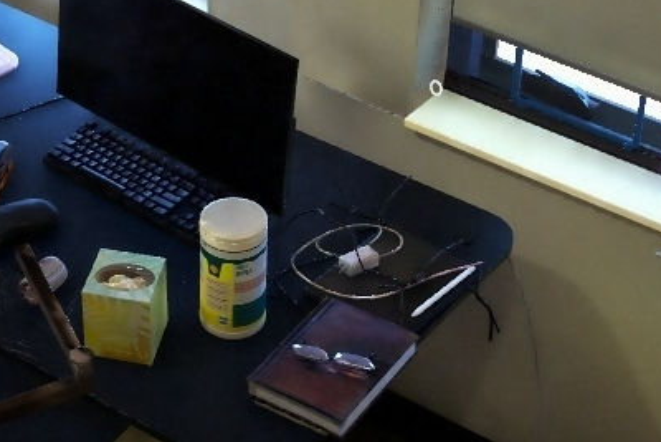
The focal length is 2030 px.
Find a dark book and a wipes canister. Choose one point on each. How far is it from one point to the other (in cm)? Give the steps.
Dark book: pixel (334, 330), depth ≈ 324.3 cm
Wipes canister: pixel (240, 308), depth ≈ 326.5 cm
Gap across the image ≈ 15.3 cm
Depth gap = 326.5 - 324.3 = 2.2 cm
Distance = sqrt(gap across the image^2 + depth gap^2) = sqrt(15.3^2 + 2.2^2) = 15.5 cm
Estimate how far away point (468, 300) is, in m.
3.856
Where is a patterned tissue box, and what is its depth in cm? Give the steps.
Pixel: (133, 295)
Opposite edges: (115, 358), (133, 253)
Span in pixels = sqrt((133 - 115)^2 + (358 - 253)^2) = 107 px
Physical span ≈ 17.1 cm
Distance from the camera = focal length * physical span / span in pixels = 2030 * 17.1 / 107 = 324.4 cm
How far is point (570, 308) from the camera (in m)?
3.698
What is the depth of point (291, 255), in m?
3.480
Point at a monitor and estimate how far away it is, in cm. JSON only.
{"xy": [195, 65], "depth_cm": 342.5}
